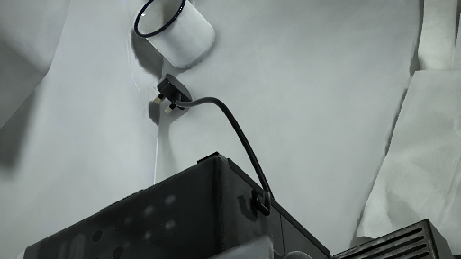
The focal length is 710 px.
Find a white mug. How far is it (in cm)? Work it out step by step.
Position in the image: (178, 41)
Edge pixels: (147, 2), (207, 52)
Size in the image = √((207 - 147)² + (52 - 2)²) = 78 px
True size ≈ 11.7 cm
Depth = focal length · true size / size in the image = 710 · 11.7 / 78 = 106.5 cm
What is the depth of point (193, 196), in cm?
48.7
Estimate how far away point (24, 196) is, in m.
0.72
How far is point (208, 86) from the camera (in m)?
0.99
